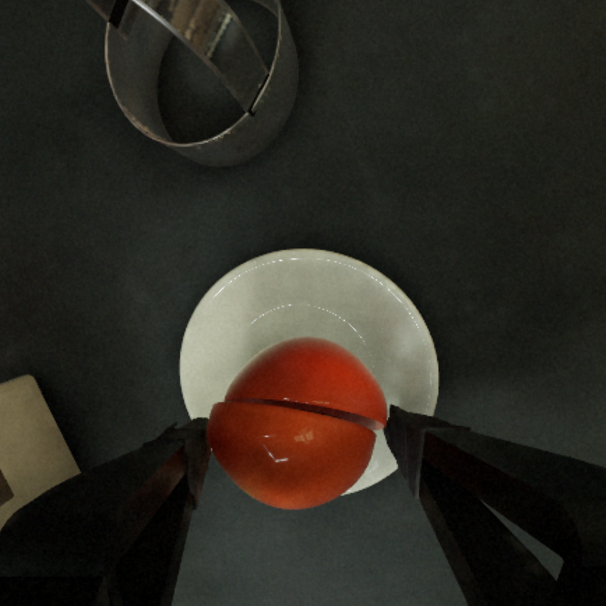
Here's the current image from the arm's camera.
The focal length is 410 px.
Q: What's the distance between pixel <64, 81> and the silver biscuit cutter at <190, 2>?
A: 108mm
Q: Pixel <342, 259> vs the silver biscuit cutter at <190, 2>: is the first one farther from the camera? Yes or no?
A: Yes
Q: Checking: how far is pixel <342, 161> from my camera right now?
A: 156mm
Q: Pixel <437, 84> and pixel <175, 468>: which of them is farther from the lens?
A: Pixel <437, 84>
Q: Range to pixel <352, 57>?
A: 153mm
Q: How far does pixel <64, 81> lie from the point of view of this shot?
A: 167mm
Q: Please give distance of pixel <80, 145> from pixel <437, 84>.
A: 137mm
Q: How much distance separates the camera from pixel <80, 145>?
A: 169mm
